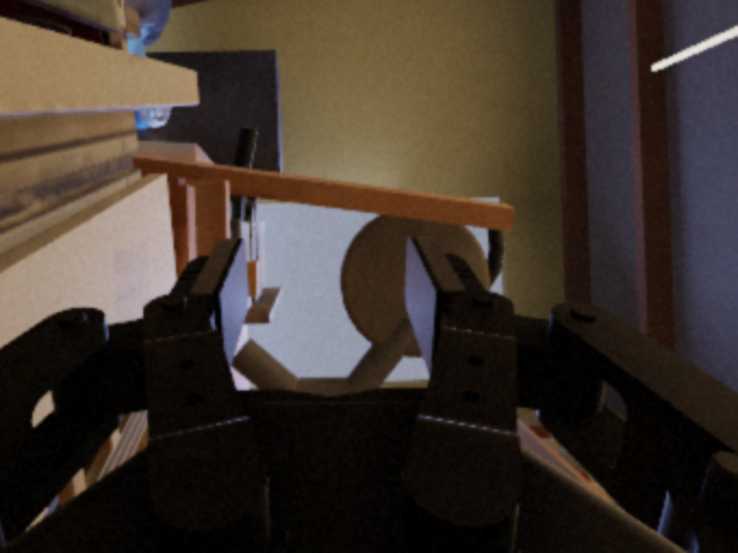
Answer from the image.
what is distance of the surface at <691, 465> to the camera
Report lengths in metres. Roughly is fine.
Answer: 0.09 metres
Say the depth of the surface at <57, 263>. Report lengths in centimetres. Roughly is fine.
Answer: 26 centimetres
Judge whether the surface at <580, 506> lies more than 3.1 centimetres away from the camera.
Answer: yes
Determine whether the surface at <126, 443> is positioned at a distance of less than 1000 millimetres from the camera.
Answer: yes
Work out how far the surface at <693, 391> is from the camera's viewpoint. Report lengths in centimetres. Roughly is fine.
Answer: 9 centimetres
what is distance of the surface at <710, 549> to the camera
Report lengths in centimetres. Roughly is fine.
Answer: 8 centimetres
